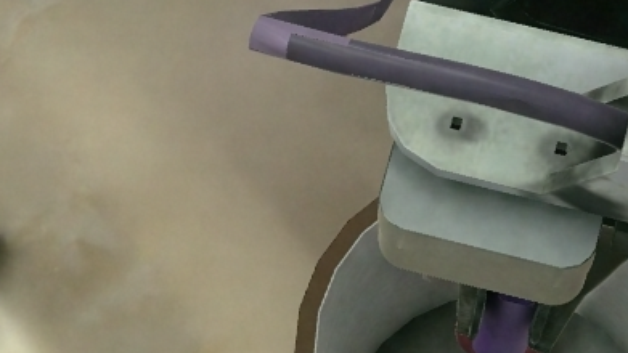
Which is closer to the camera if you compare pixel (294,275) and pixel (546,132)?
(a) pixel (546,132)
(b) pixel (294,275)
=> a
Which is closer to the camera if you compare pixel (429,113) and pixel (21,263)?
(a) pixel (429,113)
(b) pixel (21,263)
=> a
Which is closer to the camera if you compare pixel (26,210) and pixel (432,64)?
(a) pixel (432,64)
(b) pixel (26,210)
=> a
Camera distance of pixel (619,71)?
(a) 146 millimetres
(b) 834 millimetres
(c) 467 millimetres
(d) 261 millimetres
=> c
Based on this photo, what's the distance between pixel (619,71) and pixel (432,64)?
(a) 145 millimetres
(b) 83 millimetres
(c) 48 millimetres
(d) 28 millimetres
=> c
Based on this photo, what's the distance between pixel (26,210) and pixel (546,132)?
(a) 1658 millimetres
(b) 3413 millimetres
(c) 805 millimetres
(d) 391 millimetres
=> d
Please compute the straight-line distance between pixel (21,263) and pixel (429,113).
(a) 179 millimetres
(b) 378 millimetres
=> b
